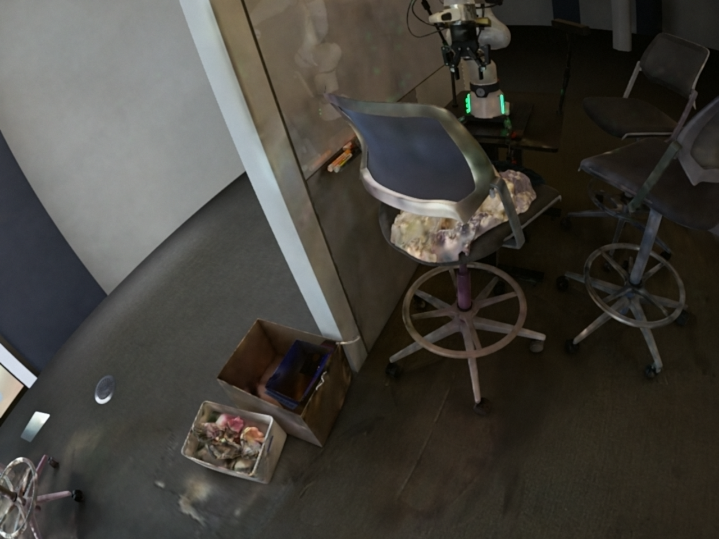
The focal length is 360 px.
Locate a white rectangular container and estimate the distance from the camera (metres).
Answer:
(255, 457), 1.227 metres

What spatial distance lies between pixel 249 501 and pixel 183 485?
0.359 meters

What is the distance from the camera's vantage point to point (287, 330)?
1582mm

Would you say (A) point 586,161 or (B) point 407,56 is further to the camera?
(B) point 407,56

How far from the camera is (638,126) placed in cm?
118.8

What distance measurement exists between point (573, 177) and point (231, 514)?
292.6 centimetres

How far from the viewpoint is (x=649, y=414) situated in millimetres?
1049

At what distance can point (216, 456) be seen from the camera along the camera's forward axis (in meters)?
1.240

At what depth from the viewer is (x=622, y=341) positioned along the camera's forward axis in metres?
1.323

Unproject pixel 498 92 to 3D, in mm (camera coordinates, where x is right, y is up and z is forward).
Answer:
(560, 714, 1271)

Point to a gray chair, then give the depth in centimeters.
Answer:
(410,142), 77.4 centimeters

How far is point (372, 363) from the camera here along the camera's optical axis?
5.295 ft

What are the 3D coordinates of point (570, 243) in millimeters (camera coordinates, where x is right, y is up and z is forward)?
(1217, 151, 1853)

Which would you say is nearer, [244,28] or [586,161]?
[244,28]

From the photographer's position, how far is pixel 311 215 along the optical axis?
1136 millimetres

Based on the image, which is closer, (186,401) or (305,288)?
(305,288)

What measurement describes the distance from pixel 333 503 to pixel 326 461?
0.600ft

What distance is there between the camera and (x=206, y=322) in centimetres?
208.7

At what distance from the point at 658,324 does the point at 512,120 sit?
3.353 feet
